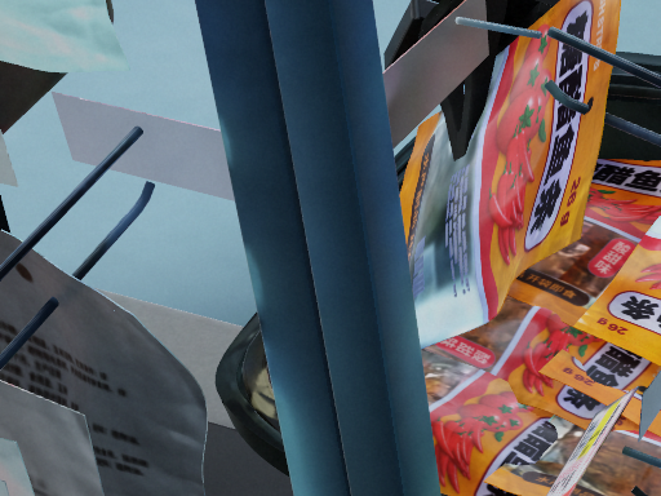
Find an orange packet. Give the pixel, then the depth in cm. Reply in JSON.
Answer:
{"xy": [564, 367], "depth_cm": 160.4}

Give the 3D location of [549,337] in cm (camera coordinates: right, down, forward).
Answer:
(14.9, 6.1, 162.8)

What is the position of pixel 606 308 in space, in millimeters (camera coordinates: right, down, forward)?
(191, 41, 1648)

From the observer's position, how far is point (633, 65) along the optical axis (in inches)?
38.30

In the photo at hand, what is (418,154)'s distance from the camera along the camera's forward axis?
1187 millimetres

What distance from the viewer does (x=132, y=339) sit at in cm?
97.4

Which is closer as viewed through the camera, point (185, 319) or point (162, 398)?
point (162, 398)

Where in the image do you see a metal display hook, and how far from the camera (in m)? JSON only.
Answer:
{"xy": [648, 78], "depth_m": 0.967}

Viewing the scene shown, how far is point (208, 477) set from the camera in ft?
5.887

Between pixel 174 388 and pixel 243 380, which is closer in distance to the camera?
pixel 174 388

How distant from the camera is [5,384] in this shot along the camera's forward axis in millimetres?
930

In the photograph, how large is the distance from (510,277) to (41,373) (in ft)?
0.680

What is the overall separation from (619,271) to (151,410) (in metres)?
0.736

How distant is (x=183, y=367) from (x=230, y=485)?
82.7 cm

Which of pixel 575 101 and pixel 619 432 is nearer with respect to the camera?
pixel 575 101

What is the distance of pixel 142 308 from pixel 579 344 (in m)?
0.483

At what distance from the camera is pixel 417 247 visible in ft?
3.708

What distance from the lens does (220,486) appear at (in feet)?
5.856

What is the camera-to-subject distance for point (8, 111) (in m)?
1.506
